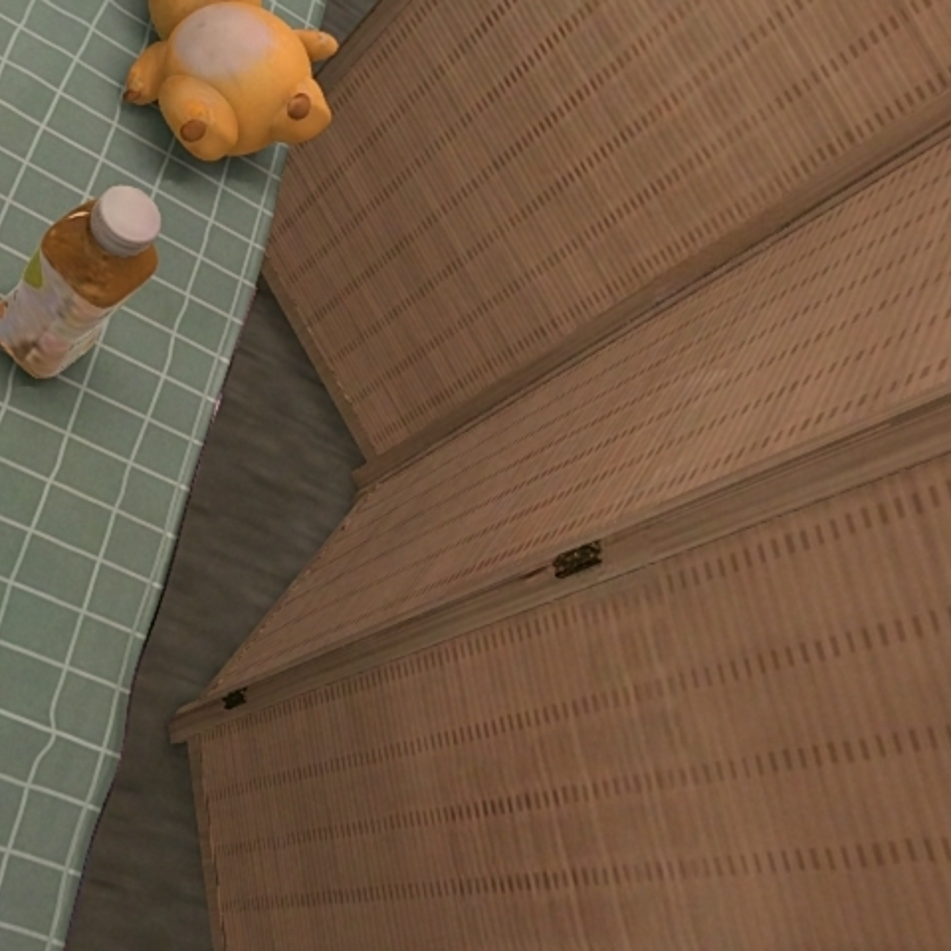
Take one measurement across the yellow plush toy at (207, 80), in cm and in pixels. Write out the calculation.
Actual size ≈ 14.7 cm
Edges: (126, 80), (312, 80)
Size in the image = 312 - 126 = 186 px
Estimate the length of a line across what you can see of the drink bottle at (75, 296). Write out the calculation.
Actual size ≈ 5.8 cm
Edges: (31, 257), (104, 321)
Size in the image = sqrt((104 - 31)^2 + (321 - 257)^2) = 97 px
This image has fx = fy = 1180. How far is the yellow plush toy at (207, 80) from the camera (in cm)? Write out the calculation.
Distance = focal length * actual size / size in the image = 1180 * 14.7 / 186 = 93.3 cm
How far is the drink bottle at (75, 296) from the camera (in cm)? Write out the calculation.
Distance = focal length * actual size / size in the image = 1180 * 5.8 / 97 = 70.6 cm
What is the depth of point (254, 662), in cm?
147.6
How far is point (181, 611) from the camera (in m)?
1.626
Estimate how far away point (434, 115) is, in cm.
148.9
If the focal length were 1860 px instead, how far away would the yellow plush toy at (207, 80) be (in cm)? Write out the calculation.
Distance = focal length * actual size / size in the image = 1860 * 14.7 / 186 = 147.0 cm
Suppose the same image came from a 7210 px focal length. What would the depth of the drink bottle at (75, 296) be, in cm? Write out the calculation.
Distance = focal length * actual size / size in the image = 7210 * 5.8 / 97 = 431.1 cm
